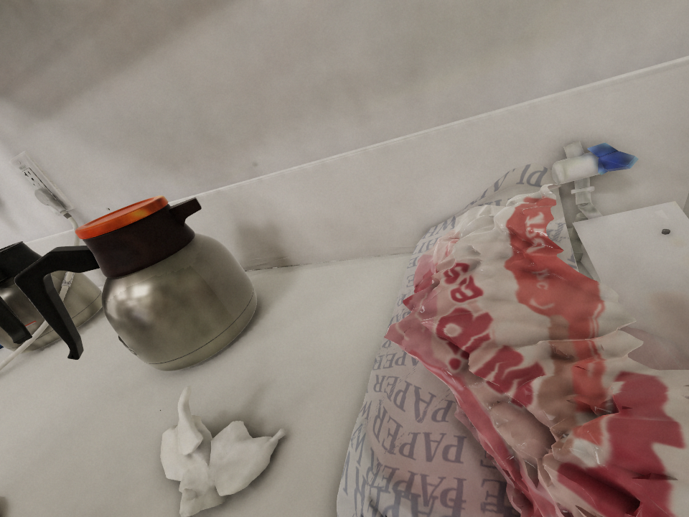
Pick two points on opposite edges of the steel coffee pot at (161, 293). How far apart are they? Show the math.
Real size ≈ 16.9 cm
Edges: (101, 234), (189, 366)
Size in pixels = √((189 - 101)² + (366 - 234)²) = 159 px
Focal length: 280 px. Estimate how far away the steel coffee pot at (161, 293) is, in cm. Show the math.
Distance = focal length × real size / size in pixels = 280 × 16.9 / 159 = 29.8 cm
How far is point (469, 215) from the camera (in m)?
0.277
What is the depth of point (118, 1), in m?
0.330
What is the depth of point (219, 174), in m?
0.430
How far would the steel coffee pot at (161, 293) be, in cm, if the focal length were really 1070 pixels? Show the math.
Distance = focal length × real size / size in pixels = 1070 × 16.9 / 159 = 113.7 cm
